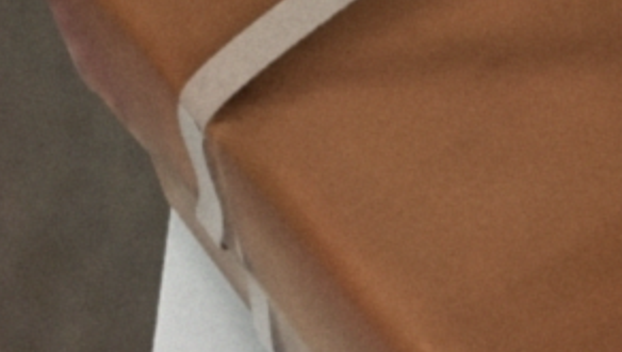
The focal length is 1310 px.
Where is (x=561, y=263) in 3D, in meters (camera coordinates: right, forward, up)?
(0.052, 0.269, -0.018)

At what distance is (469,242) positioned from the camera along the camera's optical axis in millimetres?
273

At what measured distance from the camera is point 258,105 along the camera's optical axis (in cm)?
30.3

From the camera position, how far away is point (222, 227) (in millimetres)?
337

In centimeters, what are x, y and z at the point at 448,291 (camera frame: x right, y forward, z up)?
(2.8, 26.6, -2.3)

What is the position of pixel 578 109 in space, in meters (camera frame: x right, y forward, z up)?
(0.061, 0.294, 0.015)

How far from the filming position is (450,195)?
0.921ft

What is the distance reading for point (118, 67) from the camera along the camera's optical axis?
0.35 m

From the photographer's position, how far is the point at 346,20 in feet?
1.04

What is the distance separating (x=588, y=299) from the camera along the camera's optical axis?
0.26m

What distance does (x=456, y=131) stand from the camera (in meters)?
0.29

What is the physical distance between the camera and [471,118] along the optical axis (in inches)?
11.56
